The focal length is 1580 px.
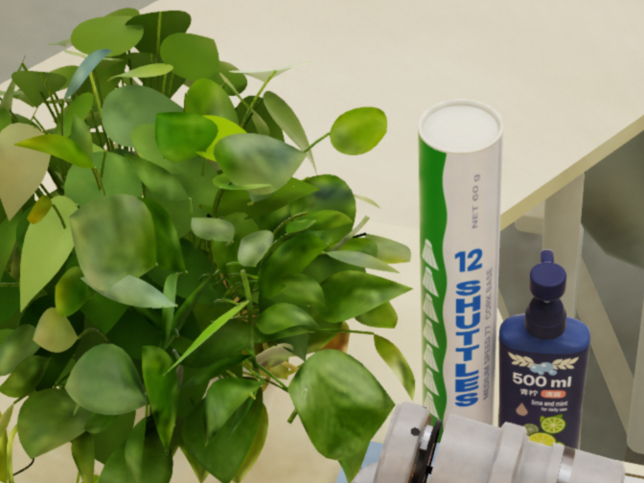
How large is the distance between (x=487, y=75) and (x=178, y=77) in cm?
59.5

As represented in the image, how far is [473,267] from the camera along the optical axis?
1.313 m

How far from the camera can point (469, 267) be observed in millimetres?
1312

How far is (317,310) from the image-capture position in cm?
135.3

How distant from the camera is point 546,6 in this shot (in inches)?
79.94

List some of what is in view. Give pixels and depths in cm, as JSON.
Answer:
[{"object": "green plant", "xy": [103, 315], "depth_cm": 125.7}]

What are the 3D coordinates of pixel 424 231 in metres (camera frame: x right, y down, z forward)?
(0.085, -0.008, 1.309)

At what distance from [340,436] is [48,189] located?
70.7 centimetres

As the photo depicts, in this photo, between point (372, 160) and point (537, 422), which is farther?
point (372, 160)

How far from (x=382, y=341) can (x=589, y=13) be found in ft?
2.685

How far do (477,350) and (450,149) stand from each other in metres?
0.228

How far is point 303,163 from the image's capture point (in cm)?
182.8

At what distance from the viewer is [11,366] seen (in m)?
1.262

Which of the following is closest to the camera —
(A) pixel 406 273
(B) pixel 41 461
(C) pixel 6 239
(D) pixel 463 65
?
(C) pixel 6 239

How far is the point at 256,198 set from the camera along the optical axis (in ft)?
4.169

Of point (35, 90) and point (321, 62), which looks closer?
point (35, 90)

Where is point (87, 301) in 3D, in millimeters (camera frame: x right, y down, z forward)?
(-185, 47, 1246)

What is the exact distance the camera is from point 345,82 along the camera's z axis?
1.935m
